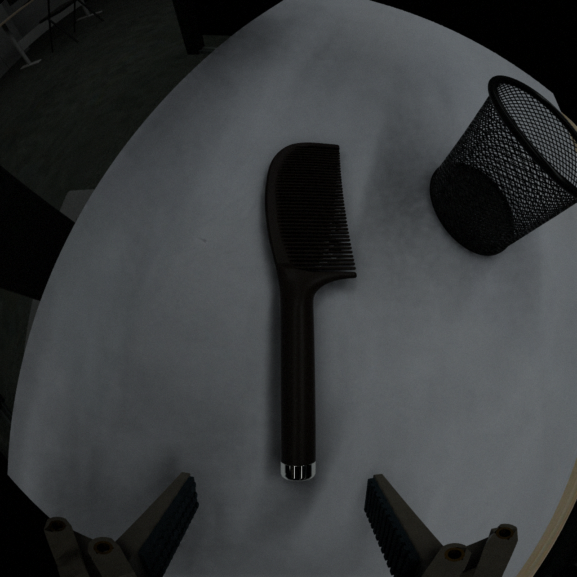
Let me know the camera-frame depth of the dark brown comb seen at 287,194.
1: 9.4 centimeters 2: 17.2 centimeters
2: 17.2 centimeters
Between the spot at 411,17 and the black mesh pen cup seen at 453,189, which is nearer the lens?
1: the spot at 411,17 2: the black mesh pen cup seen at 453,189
2: the black mesh pen cup seen at 453,189
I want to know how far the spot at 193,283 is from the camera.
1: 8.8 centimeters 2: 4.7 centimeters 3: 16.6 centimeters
3: 16.6 centimeters
